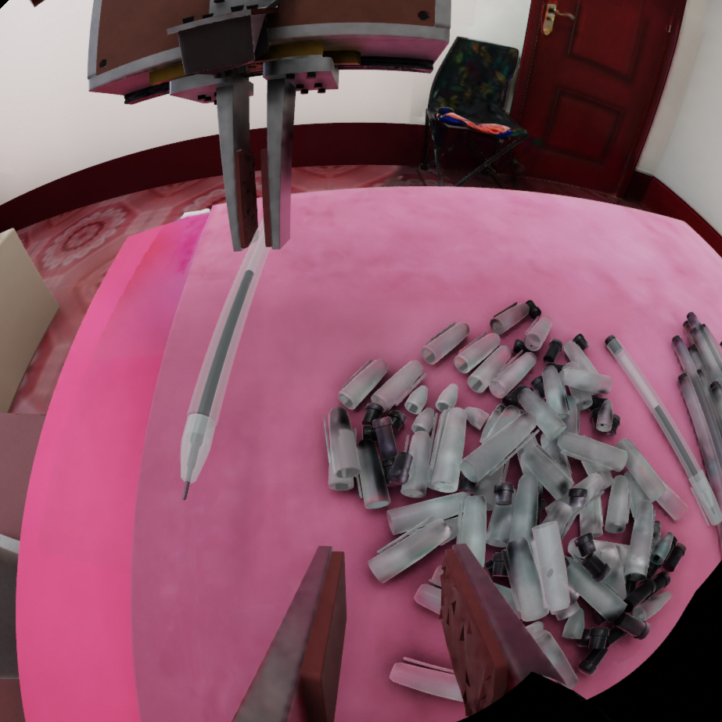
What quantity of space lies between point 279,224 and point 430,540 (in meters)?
0.139

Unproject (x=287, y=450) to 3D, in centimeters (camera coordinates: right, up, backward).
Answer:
(-3.4, -4.1, -16.0)

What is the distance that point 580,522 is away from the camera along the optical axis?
0.132 metres

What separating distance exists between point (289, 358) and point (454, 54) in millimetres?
1740

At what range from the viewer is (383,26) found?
0.289 ft

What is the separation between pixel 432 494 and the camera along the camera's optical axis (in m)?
0.147

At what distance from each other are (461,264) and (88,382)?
0.271 m

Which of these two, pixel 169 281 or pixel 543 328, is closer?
pixel 543 328

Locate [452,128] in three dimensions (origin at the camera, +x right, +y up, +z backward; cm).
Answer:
(44.6, 116.8, -149.6)

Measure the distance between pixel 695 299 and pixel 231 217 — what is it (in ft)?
1.345

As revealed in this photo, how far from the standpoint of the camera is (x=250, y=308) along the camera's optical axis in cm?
21.8

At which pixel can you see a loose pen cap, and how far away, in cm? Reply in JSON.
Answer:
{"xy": [640, 529], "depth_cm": 11.2}

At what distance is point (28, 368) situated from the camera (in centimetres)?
83.8

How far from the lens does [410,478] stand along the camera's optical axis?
14.2 centimetres

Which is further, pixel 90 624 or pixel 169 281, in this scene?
pixel 169 281

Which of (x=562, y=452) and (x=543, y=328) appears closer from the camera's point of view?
(x=562, y=452)

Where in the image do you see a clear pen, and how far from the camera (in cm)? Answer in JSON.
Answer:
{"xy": [246, 281], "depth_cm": 12.9}

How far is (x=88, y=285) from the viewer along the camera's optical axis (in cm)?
108.5

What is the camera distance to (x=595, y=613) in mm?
103
